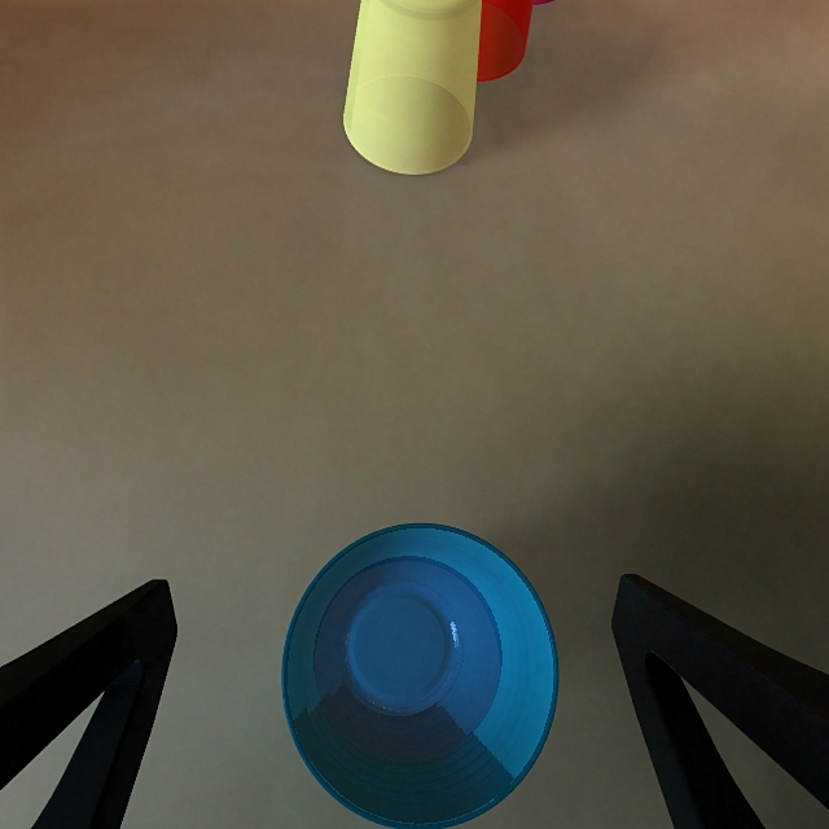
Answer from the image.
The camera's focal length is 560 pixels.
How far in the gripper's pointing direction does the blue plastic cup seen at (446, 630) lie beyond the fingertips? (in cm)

6cm

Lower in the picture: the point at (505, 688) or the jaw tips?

the point at (505, 688)

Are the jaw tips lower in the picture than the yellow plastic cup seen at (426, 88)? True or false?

true

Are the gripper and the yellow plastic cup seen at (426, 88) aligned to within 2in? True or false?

false

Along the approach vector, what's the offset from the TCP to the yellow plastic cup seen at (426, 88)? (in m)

0.23m

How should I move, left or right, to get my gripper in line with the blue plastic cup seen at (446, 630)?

right

